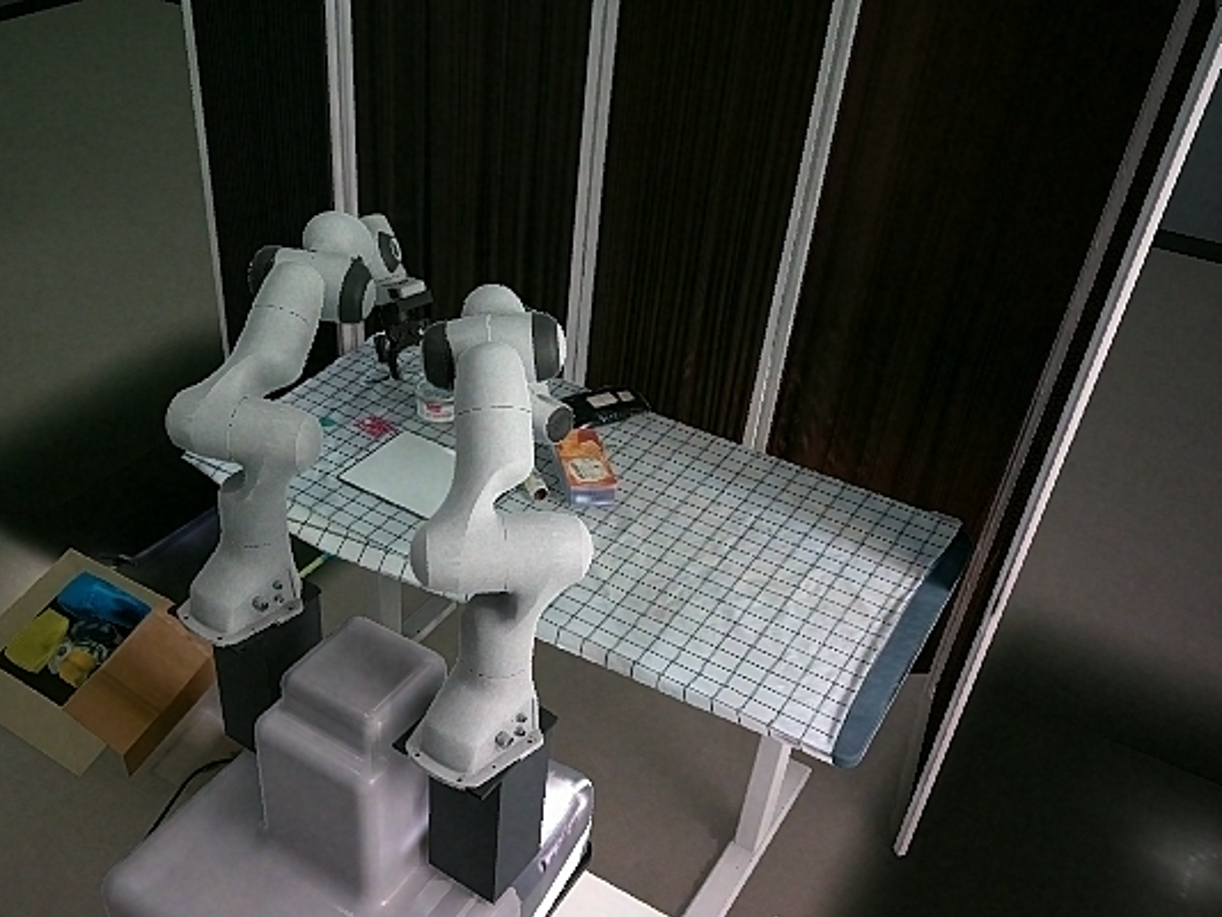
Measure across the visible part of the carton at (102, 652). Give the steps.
Physical span: about 44.5 cm
Endpoints: (25, 740), (155, 593)
Apparent span = sqrt((155 - 25)^2 + (740 - 593)^2) = 196 px
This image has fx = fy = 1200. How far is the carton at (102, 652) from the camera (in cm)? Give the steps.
Distance = focal length * physical span / apparent span = 1200 * 44.5 / 196 = 272.4 cm
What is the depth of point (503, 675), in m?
1.76
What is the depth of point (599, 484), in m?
2.32
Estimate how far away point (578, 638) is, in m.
2.05
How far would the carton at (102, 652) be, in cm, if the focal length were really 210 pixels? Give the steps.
Distance = focal length * physical span / apparent span = 210 * 44.5 / 196 = 47.7 cm
